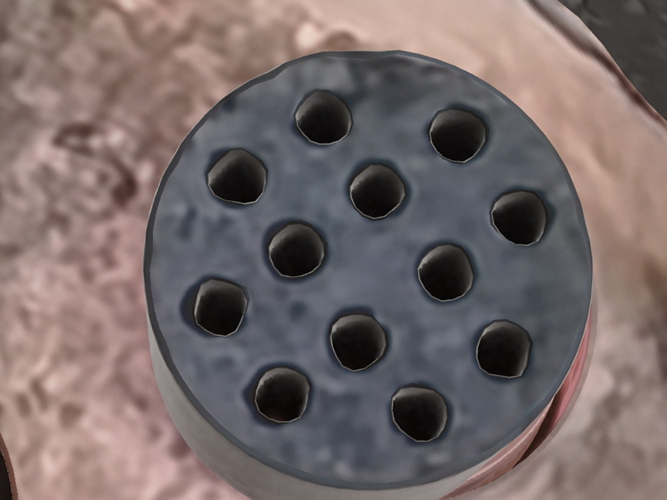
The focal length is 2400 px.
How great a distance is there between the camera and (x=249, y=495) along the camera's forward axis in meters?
0.607

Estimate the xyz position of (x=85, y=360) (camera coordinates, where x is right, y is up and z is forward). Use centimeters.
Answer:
(-6.5, -2.9, 62.7)

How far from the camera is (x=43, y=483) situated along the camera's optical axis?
2.040 ft

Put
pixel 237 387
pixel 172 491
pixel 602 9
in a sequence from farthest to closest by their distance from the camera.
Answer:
pixel 602 9, pixel 172 491, pixel 237 387

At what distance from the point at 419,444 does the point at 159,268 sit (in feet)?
0.227

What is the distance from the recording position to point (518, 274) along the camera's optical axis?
1.756ft

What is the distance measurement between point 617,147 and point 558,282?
4.15 inches

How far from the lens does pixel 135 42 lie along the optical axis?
63.6 cm

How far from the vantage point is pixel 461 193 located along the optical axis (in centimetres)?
53.8

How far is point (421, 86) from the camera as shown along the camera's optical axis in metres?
0.542

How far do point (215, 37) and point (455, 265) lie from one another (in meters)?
0.124

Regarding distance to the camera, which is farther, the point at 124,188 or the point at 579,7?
the point at 579,7

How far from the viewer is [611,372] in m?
0.627

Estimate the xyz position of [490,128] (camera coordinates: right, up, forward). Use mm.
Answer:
(35, 27, 541)

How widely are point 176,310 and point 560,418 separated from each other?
0.459 ft

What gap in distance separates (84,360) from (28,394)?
0.055 ft

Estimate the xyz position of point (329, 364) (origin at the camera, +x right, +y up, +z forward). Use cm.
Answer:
(-0.1, -2.5, 52.9)

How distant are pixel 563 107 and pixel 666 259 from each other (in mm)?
49

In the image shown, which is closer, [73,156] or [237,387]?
[237,387]

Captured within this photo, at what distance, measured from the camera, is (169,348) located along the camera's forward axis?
527 mm

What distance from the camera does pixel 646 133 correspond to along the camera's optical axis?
0.626m

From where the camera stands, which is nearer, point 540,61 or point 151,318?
point 151,318

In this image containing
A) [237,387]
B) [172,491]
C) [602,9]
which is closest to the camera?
[237,387]
